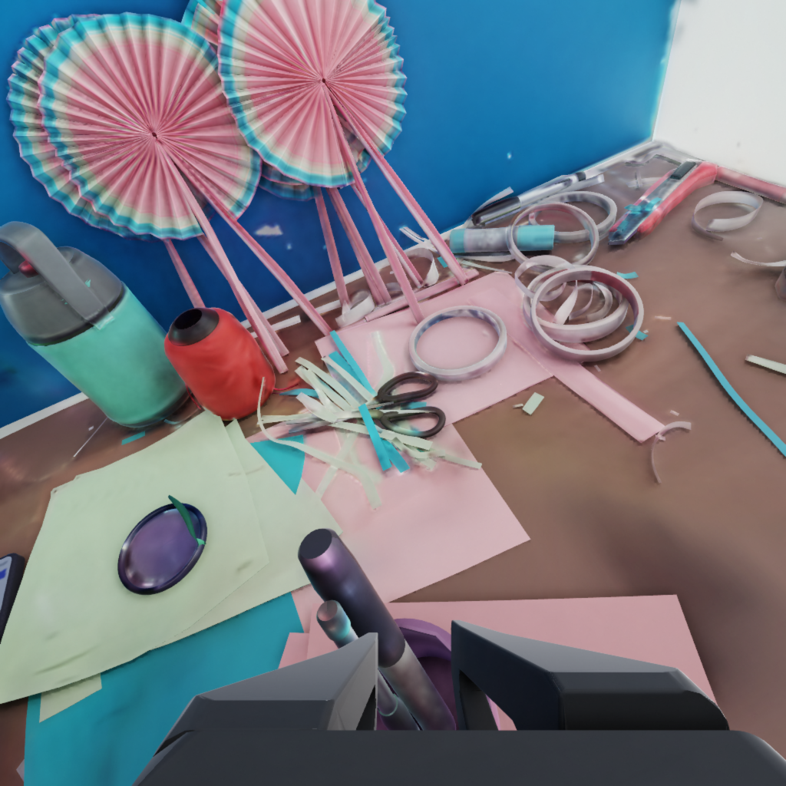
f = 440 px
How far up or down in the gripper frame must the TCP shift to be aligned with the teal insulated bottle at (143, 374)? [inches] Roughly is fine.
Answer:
up: 4 inches
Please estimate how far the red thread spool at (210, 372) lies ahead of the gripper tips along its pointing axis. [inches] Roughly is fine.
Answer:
10 inches
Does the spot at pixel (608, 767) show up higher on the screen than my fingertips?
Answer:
no
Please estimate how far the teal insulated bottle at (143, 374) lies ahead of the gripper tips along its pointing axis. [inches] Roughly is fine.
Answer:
11 inches
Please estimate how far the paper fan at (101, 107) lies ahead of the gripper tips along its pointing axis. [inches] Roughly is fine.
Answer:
8 inches
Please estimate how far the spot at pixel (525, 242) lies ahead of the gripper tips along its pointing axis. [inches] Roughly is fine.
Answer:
13 inches
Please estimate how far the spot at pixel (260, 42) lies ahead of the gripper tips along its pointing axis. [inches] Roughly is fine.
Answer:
8 inches
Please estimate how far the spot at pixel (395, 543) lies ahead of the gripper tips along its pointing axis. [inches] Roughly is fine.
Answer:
7 inches
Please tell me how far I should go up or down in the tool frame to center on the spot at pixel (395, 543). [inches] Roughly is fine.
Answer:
down: 1 inch
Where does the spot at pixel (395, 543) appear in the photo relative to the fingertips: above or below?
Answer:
above
